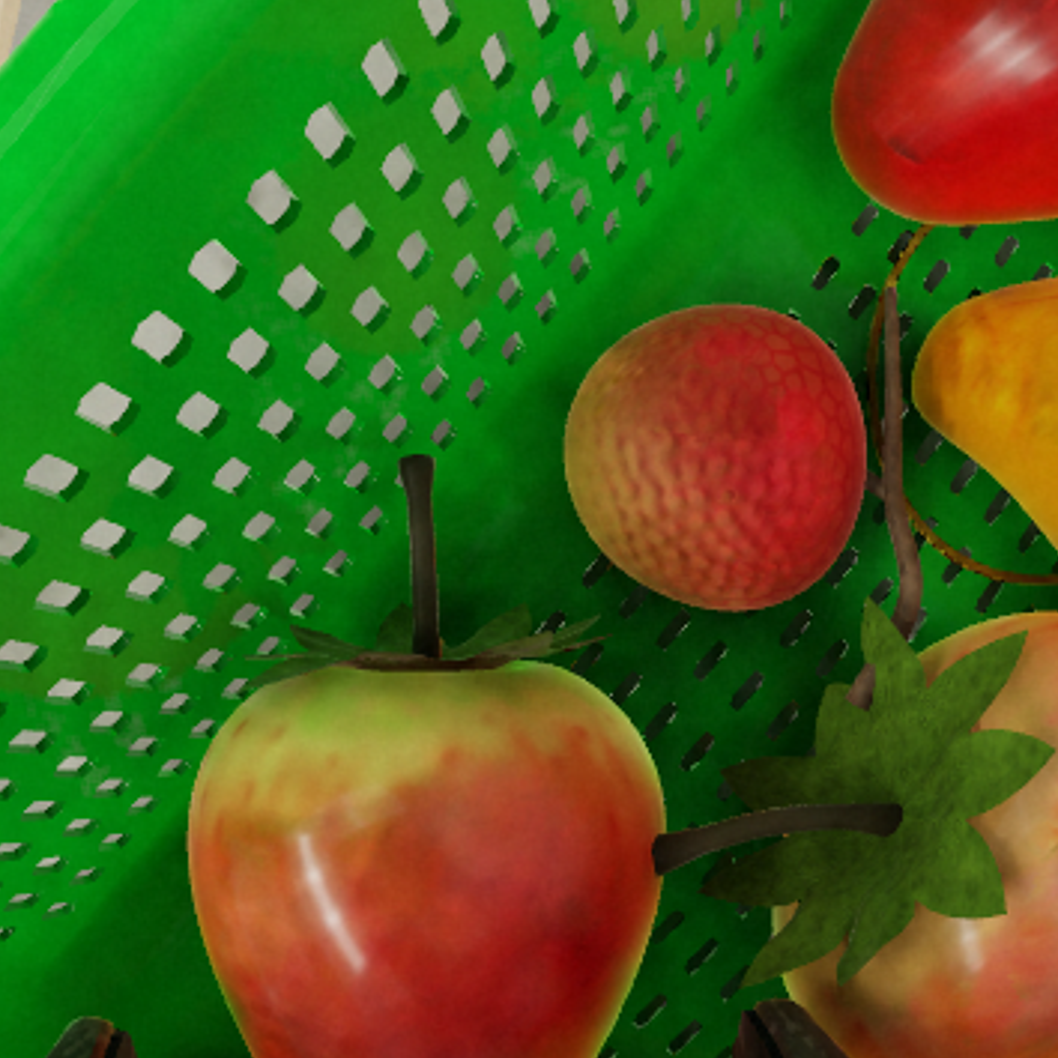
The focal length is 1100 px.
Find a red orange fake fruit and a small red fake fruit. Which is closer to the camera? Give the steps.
Red orange fake fruit: at (378, 865), depth ≈ 9.6 cm
Small red fake fruit: at (688, 473), depth ≈ 11.9 cm
Compare the depths: 9.6 < 11.9
Closer: red orange fake fruit
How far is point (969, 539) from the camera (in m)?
0.148
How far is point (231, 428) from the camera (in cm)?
10.2
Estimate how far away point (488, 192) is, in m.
0.110
